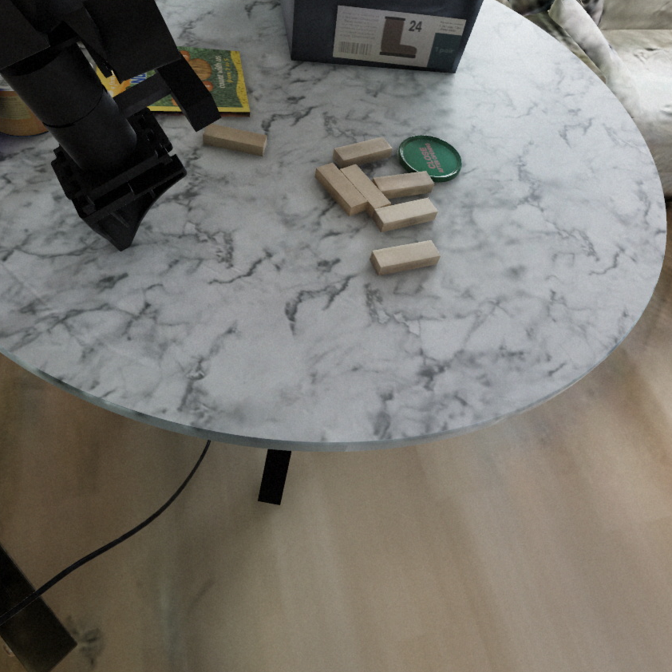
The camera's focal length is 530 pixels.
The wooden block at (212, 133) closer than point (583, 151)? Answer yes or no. yes
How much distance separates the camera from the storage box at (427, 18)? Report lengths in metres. 0.76m
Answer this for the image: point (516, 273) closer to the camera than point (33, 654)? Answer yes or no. yes
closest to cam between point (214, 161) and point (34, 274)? point (34, 274)
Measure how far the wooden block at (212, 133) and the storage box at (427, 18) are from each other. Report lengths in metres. 0.37m
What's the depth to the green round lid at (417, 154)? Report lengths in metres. 0.70m
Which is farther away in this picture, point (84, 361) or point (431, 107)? point (431, 107)
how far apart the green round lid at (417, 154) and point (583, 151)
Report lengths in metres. 0.26m
